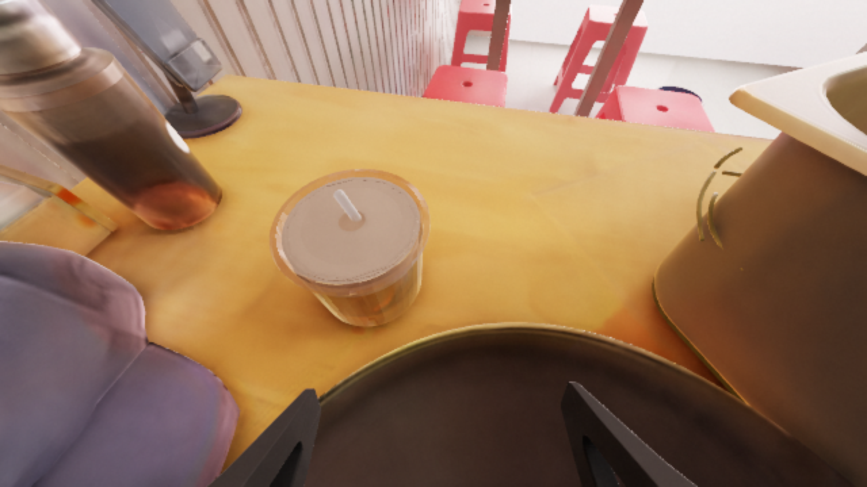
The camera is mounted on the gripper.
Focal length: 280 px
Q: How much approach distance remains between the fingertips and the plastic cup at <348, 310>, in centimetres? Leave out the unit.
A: 7
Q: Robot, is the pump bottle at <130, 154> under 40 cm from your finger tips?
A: yep
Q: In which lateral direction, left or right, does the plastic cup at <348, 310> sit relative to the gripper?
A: left
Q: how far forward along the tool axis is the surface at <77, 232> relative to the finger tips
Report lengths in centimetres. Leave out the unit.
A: 15
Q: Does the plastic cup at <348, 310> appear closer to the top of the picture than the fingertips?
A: yep
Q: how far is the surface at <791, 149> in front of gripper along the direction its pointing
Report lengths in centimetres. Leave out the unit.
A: 6
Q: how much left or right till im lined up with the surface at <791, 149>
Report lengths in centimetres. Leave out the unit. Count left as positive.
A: -15
